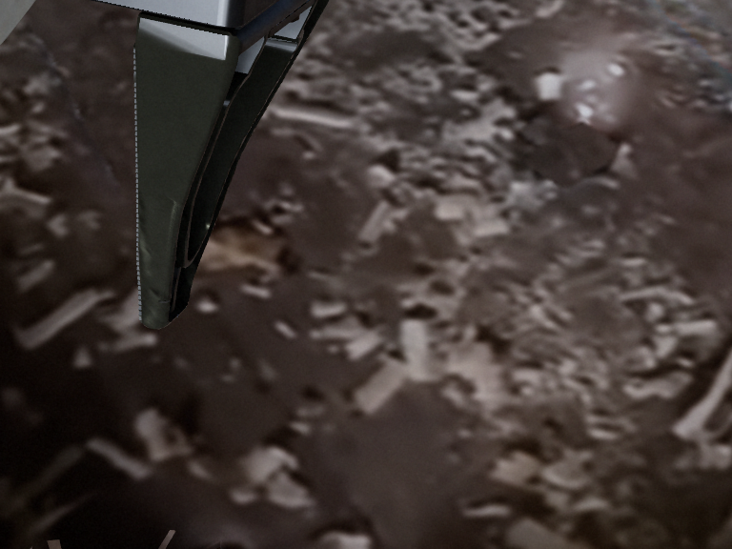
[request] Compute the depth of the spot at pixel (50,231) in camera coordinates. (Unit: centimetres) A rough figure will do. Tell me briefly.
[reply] Somewhere near 58cm.
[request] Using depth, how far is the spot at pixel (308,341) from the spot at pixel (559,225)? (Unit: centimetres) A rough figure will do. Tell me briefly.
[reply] approx 7cm
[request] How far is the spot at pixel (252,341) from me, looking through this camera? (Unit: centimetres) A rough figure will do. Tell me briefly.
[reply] Roughly 56cm.
